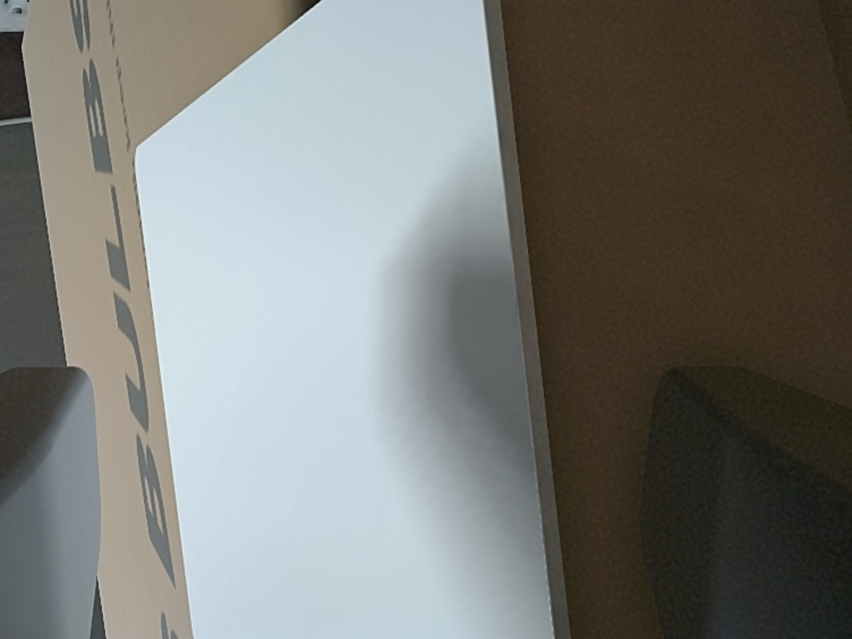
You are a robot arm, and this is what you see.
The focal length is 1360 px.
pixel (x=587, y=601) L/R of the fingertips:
right
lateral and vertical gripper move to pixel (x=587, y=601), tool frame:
right by 0.016 m / down by 0.017 m
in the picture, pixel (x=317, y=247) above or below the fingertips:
above
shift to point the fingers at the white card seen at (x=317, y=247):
left by 0.002 m / up by 0.006 m
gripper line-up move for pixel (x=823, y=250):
right by 0.035 m / up by 0.002 m
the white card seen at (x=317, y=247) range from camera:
0.088 m
